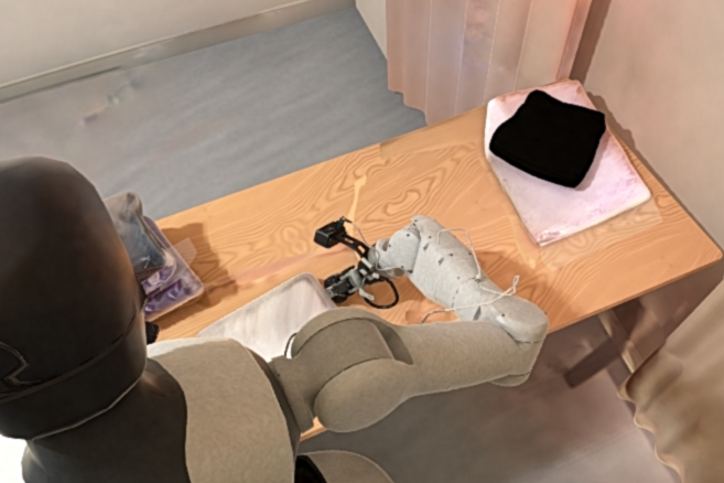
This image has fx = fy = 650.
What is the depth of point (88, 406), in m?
0.504
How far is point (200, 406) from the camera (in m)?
0.631
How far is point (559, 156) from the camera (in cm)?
147.9
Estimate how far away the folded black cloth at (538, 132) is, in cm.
149.4
